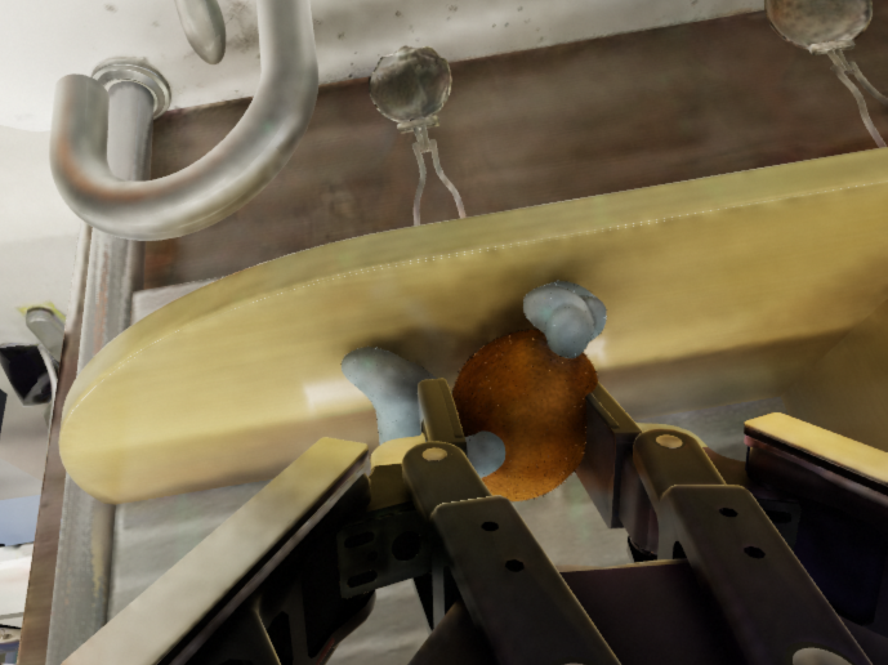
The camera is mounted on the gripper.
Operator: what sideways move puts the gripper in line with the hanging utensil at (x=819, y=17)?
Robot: Right 0.18 m
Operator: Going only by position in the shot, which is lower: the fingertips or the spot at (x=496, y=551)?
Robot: The spot at (x=496, y=551)
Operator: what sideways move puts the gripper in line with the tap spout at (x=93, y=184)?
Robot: Left 0.12 m
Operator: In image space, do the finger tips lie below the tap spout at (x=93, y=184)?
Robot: Yes
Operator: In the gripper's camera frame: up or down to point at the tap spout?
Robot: Up
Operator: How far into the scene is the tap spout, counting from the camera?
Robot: 0.21 m
